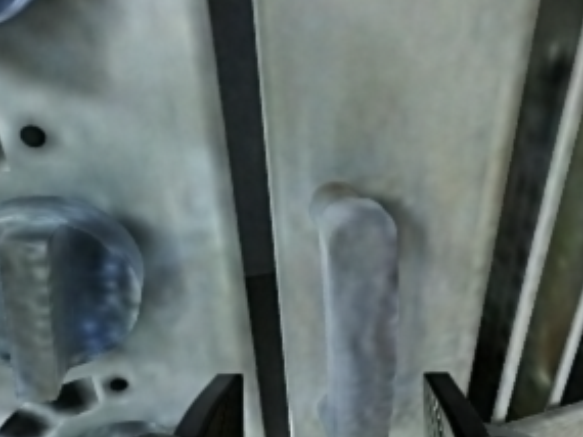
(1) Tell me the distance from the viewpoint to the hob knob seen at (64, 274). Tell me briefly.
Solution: Roughly 0.105 meters from the viewpoint.
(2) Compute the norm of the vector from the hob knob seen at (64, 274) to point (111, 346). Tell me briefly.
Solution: 0.022 meters
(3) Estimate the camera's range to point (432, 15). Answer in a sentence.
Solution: It's roughly 0.111 meters from the lens.
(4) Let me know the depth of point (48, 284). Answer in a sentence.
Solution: Point (48, 284) sits about 0.095 meters away.
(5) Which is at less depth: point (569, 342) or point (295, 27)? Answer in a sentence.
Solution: Point (295, 27) sits closer.
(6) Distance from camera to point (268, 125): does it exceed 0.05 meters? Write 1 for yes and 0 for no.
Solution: 1
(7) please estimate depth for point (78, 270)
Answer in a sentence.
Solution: It's roughly 0.107 meters from the lens.
